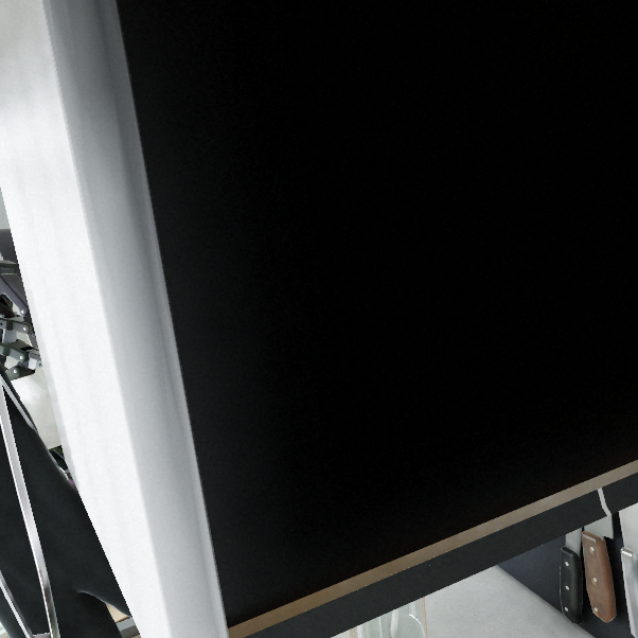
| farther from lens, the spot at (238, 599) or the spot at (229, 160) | the spot at (238, 599) |
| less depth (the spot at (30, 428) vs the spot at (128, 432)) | the spot at (128, 432) |
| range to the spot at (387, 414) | 309 millimetres |
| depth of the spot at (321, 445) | 295 millimetres |
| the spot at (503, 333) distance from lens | 331 millimetres |
